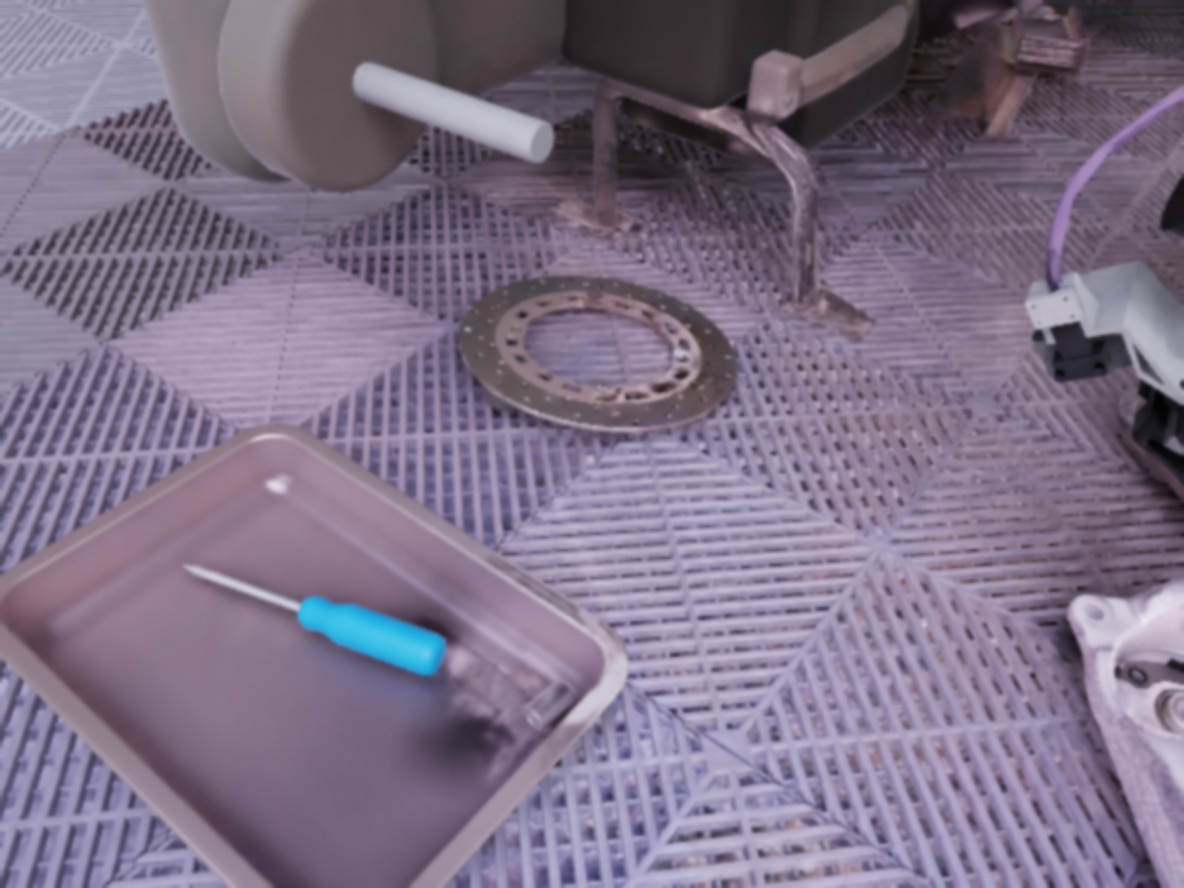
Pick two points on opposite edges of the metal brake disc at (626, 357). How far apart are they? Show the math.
Physical size: about 22.7 cm
Edges: (458, 330), (736, 376)
Size in the image = sqrt((736 - 458)^2 + (376 - 330)^2) = 282 px
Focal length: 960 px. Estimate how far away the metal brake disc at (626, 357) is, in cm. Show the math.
Distance from the camera = focal length * physical size / size in the image = 960 * 22.7 / 282 = 77.3 cm
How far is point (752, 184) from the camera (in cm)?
105.7
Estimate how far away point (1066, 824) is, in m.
0.513
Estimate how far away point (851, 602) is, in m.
0.622
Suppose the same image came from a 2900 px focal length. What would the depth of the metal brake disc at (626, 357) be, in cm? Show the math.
Distance from the camera = focal length * physical size / size in the image = 2900 * 22.7 / 282 = 233.4 cm
